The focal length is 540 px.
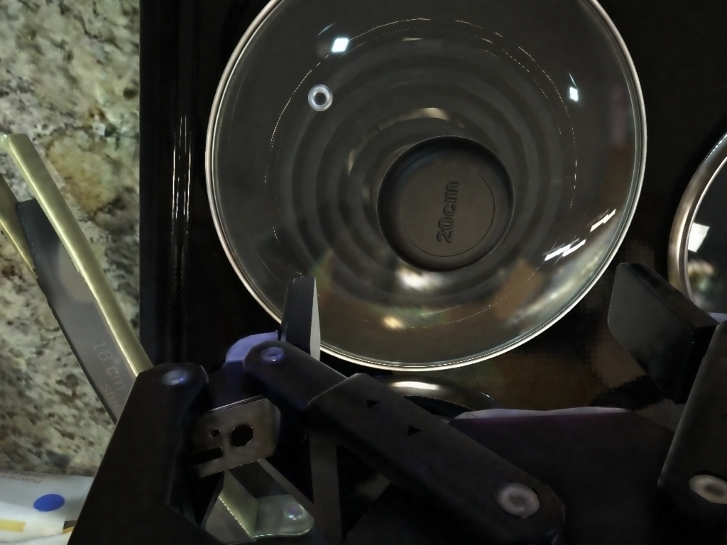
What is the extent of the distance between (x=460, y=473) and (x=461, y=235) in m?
0.144

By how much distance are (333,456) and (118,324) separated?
0.423 feet

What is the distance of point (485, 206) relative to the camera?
205 millimetres

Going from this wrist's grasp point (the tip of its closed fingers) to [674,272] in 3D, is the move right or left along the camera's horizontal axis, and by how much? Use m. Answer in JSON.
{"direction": "right", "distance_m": 0.148}

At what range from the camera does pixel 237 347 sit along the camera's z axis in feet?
0.404

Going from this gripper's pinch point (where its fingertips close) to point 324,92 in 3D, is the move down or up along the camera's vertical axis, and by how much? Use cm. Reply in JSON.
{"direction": "up", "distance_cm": 7.8}

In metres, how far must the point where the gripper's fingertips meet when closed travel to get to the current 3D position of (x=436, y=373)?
0.178

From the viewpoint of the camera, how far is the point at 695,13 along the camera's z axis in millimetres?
263

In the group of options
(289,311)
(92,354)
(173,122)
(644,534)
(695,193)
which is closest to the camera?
(644,534)

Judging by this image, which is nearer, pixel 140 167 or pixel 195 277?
pixel 140 167

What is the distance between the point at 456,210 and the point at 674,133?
16.0 cm

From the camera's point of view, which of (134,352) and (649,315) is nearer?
(649,315)

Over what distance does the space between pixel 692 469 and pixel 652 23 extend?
0.261 m

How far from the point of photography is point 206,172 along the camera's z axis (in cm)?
24.6

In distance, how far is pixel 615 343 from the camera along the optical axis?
33.5cm

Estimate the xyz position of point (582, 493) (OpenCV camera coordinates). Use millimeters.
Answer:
(32, 32, 78)

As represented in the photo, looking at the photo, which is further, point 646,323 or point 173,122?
point 173,122

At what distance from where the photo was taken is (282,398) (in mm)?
99

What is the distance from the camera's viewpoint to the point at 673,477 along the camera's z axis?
0.072 m

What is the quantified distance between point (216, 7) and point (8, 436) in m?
0.349

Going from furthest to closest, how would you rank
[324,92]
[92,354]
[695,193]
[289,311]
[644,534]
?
1. [695,193]
2. [324,92]
3. [92,354]
4. [289,311]
5. [644,534]

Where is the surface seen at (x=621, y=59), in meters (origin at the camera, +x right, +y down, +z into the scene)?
(0.113, -0.093, 0.236)

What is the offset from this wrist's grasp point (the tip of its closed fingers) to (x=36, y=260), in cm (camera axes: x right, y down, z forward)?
(-13.7, -0.7, 0.9)

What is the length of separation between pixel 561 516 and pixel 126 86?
0.325m

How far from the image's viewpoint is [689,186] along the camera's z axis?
0.290 m

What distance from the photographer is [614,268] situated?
1.033 feet

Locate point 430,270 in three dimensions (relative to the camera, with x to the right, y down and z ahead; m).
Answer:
(0.027, -0.001, 0.218)
